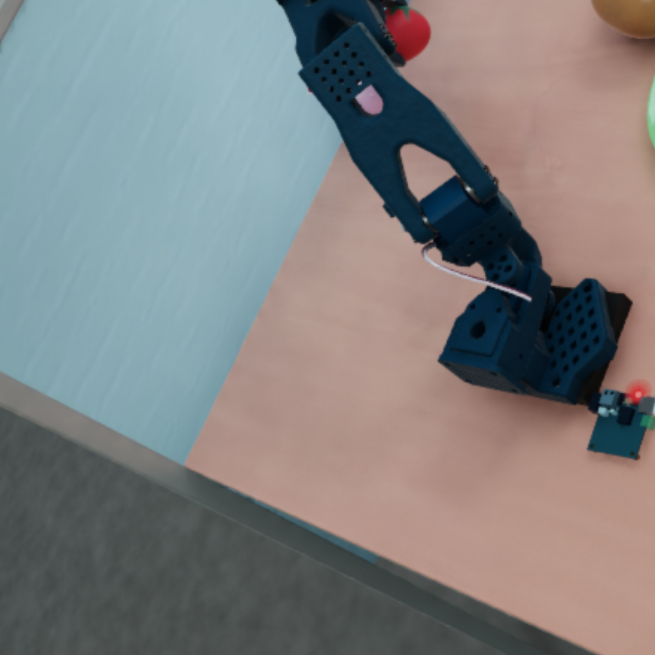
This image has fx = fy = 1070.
Query: Compute the norm of the vector from the brown kiwi at [649, 5] to the circuit board at [621, 408]. (Unit: cm) Roughly is fine.
Result: 30
Query: Which is closer to the camera if you compare the circuit board at [621, 408] and the spot at pixel [207, 648]?
Result: circuit board at [621, 408]
Query: The brown kiwi at [649, 5]: more than 200 centimeters from the lens or not?
Result: no
Query: At what distance from the camera does the spot at pixel [216, 399] appear? (Unit: cm) Roughly is fine.
Result: 97
Query: Work out how far the spot at pixel [216, 399] is from the spot at pixel [637, 645]. (Unit: cm) Roughly is fine.
Result: 45
